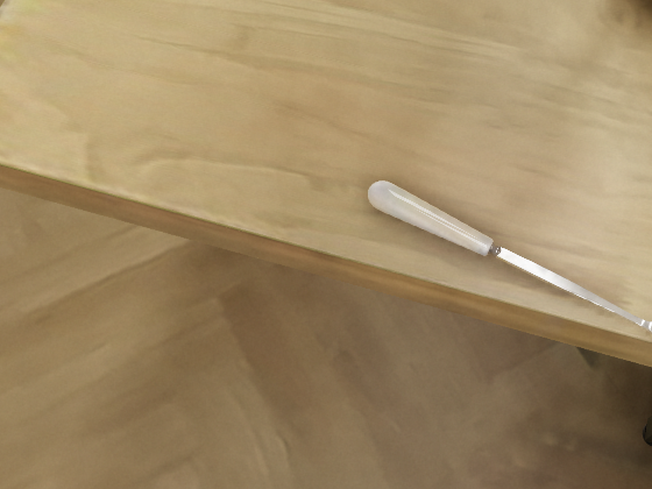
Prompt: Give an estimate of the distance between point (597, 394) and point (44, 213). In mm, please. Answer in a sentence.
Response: distance from point (597, 394) to point (44, 213) is roughly 786 millimeters

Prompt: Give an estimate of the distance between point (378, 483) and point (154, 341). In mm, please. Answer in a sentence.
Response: distance from point (378, 483) to point (154, 341) is roughly 341 millimeters

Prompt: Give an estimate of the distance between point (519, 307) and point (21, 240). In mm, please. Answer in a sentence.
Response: distance from point (519, 307) to point (21, 240) is roughly 946 millimeters

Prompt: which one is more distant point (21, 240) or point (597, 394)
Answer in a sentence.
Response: Measured from the camera, the farther of point (21, 240) and point (597, 394) is point (21, 240).

